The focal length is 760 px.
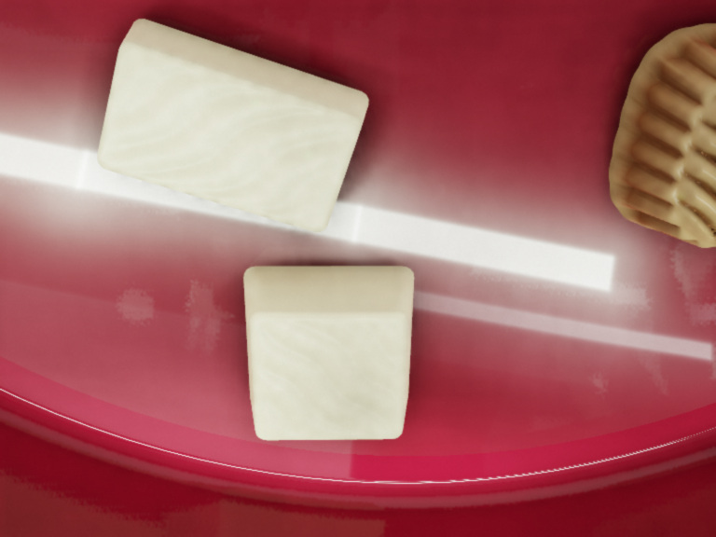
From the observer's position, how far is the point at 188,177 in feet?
0.345

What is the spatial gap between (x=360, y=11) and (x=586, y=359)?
2.79 inches

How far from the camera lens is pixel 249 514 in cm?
13.8

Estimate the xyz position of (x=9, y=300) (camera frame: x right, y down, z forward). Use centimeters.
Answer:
(-5.7, 0.5, 12.6)

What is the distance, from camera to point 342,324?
115 mm

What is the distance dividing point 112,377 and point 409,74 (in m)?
0.072

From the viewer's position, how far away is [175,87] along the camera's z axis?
10.0 centimetres

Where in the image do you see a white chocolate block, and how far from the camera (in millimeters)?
[308, 353], 117 millimeters

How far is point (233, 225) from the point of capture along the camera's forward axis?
12.2cm

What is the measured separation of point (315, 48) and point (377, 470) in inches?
3.05

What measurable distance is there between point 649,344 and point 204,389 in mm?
78

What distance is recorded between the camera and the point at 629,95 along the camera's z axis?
0.374ft

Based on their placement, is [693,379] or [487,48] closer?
[487,48]

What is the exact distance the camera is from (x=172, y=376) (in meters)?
0.133

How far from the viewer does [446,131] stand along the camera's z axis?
0.116 m

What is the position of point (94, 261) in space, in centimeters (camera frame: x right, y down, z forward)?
(-4.3, -0.1, 12.3)
